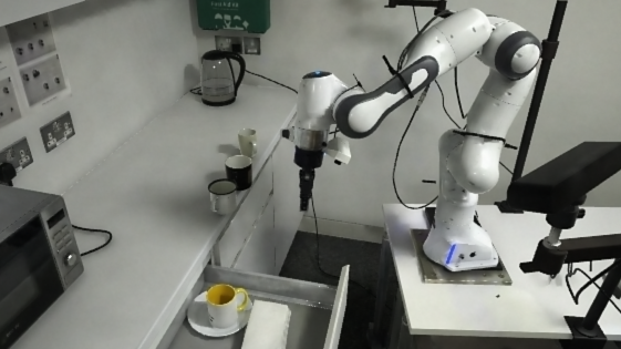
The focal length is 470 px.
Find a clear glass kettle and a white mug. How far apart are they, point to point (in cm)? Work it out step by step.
Clear glass kettle: at (211, 61), depth ≈ 215.9 cm
White mug: at (225, 294), depth ≈ 136.9 cm
Difference in the image plane ≈ 88.9 cm
Depth difference = 215.9 - 136.9 = 79.0 cm
Straight-line distance = √(difference in the image plane² + depth difference²) = √(88.9² + 79.0²) = 118.9 cm
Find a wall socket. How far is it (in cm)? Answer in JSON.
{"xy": [20, 162], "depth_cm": 139.7}
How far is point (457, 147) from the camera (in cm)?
130.1
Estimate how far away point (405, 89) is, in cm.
104.9
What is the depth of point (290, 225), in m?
2.479
